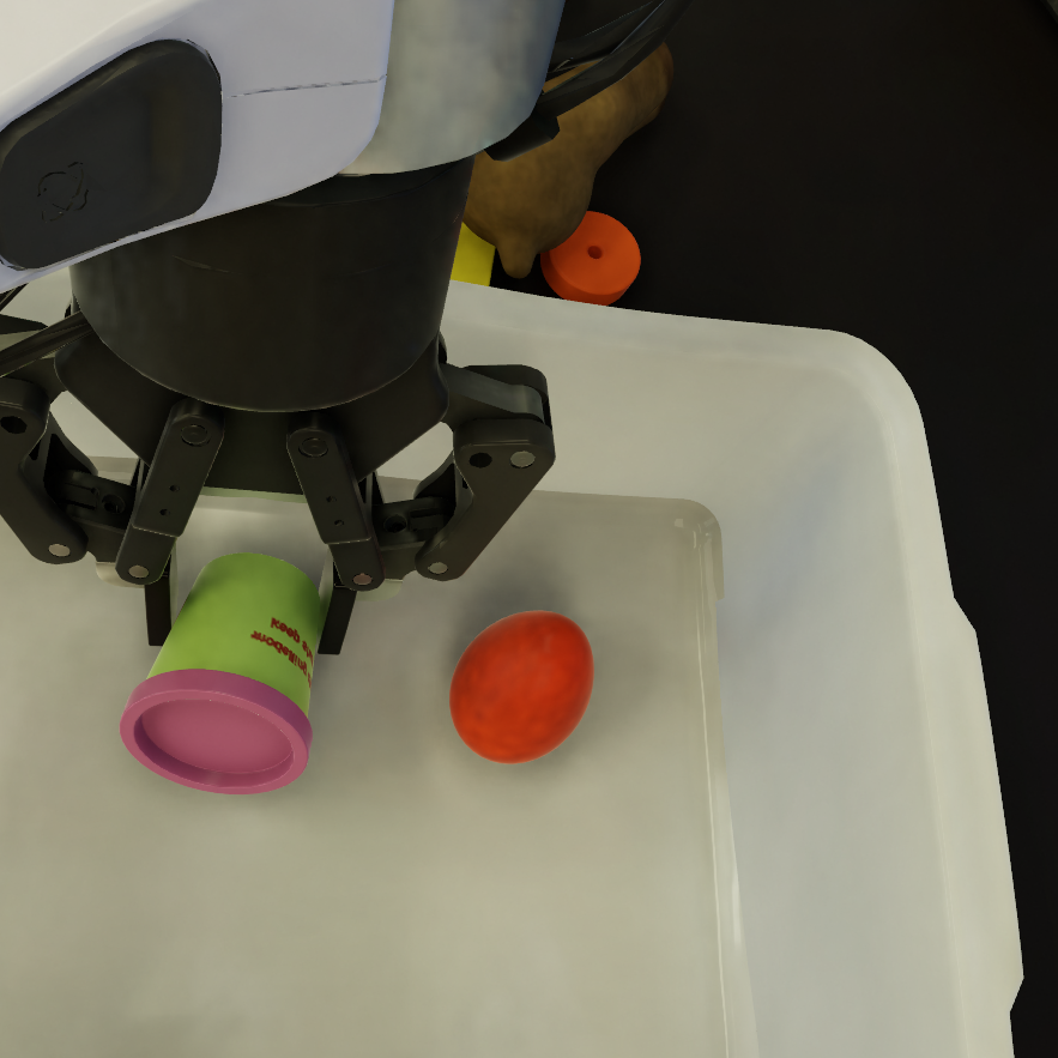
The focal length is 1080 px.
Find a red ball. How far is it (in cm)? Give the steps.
Pixel: (526, 691)
Edge pixels: (465, 743), (580, 628)
Size in the image = √((580 - 465)² + (743 - 628)²) = 163 px
Real size ≈ 5.0 cm
Depth = focal length · real size / size in the image = 1080 · 5.0 / 163 = 33.1 cm
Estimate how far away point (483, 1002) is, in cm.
32.6
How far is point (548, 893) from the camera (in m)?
0.339
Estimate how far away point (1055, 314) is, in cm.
45.2
